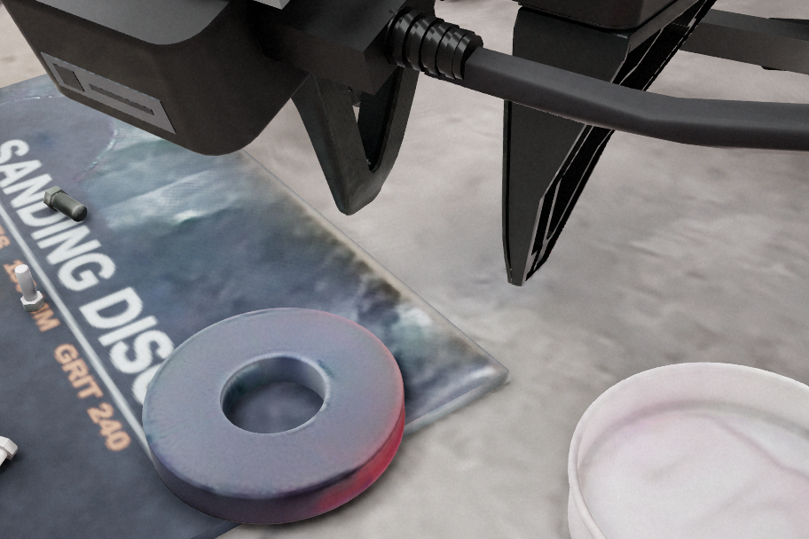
* **nearer of the thick grey ring and the dark grey bolt at (69, 204):** thick grey ring
* **the thick grey ring aperture needed (centimetres):** 9.5
* **Euclidean the thick grey ring at (205, 370)–the dark grey bolt at (69, 204) (centimetres):** 15.1
